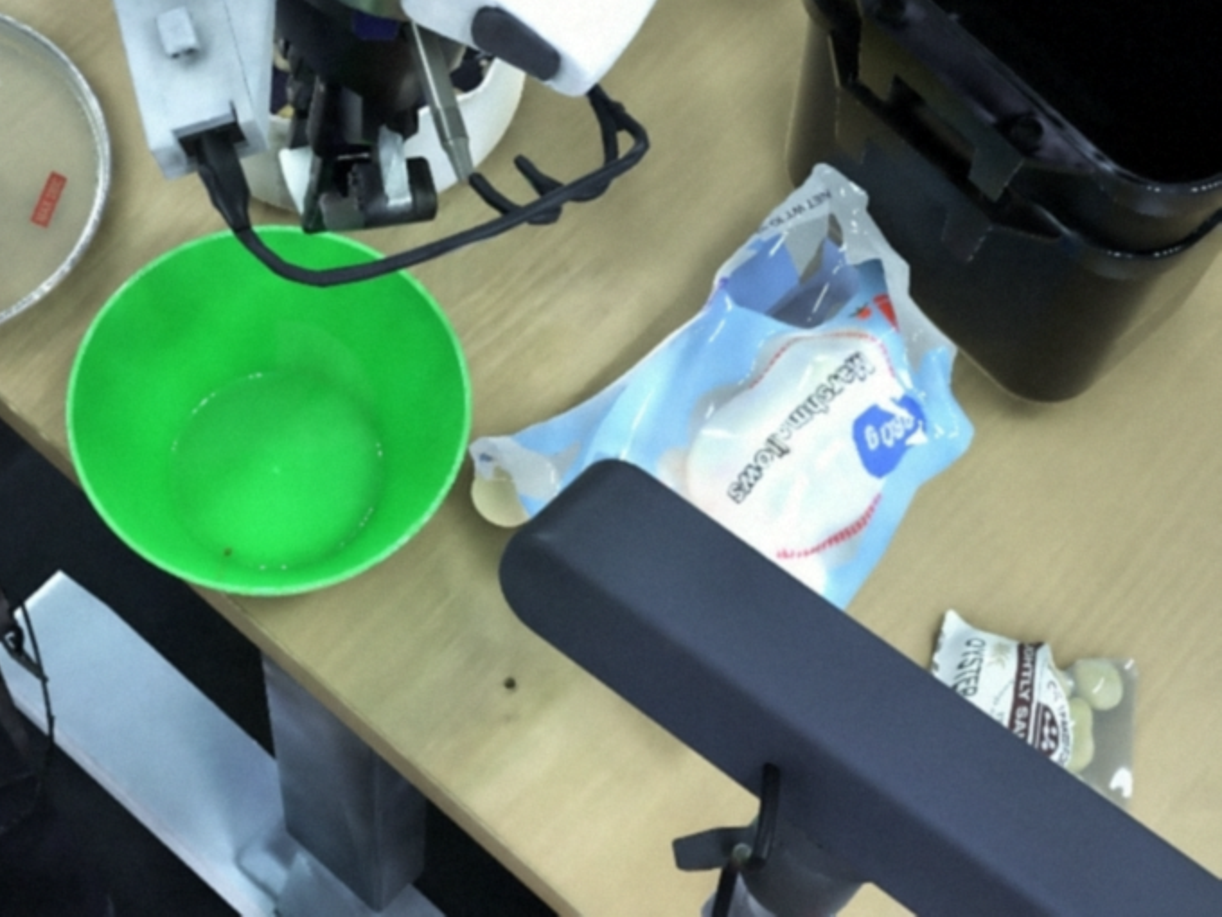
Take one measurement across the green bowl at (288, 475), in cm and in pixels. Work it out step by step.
Physical span ≈ 15.6 cm
Edge pixels: (70, 375), (459, 463)
Apparent span = sqrt((459 - 70)^2 + (463 - 375)^2) = 399 px
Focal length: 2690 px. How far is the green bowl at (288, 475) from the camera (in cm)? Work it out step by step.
Distance = focal length * physical span / apparent span = 2690 * 15.6 / 399 = 105.2 cm
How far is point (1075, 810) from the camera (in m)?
0.544
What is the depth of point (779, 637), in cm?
55.7
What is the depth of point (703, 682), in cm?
55.5
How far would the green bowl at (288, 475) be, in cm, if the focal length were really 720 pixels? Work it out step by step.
Distance = focal length * physical span / apparent span = 720 * 15.6 / 399 = 28.2 cm
